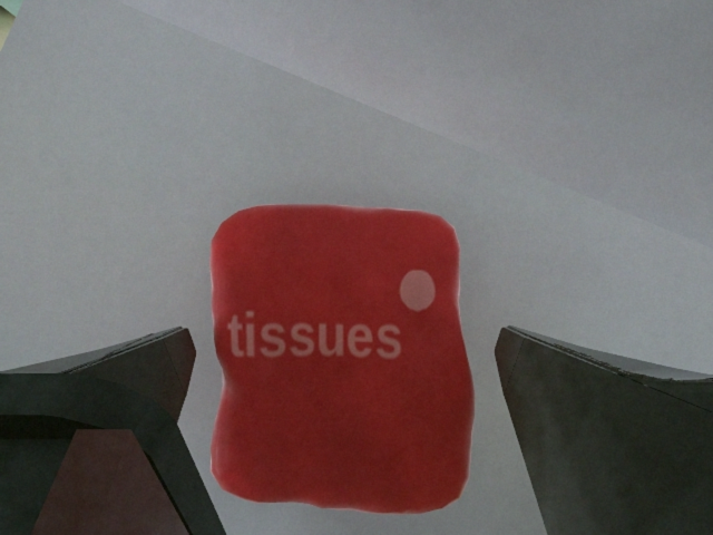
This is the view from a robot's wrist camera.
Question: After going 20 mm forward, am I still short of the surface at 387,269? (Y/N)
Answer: N.

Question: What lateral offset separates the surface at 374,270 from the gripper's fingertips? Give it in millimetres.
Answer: 8 to the right

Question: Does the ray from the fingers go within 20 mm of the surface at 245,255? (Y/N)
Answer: N.

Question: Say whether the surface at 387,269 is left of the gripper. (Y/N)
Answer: N.

